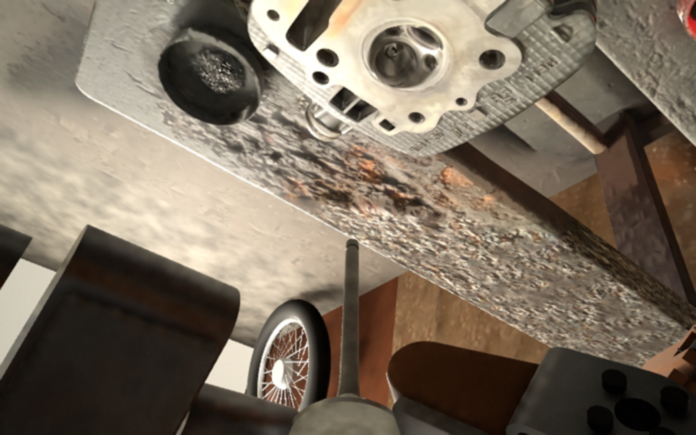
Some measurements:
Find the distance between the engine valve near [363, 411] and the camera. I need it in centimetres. 10.0 centimeters
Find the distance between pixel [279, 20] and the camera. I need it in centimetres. 28.4 centimeters
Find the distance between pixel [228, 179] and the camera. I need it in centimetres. 145.8 centimeters
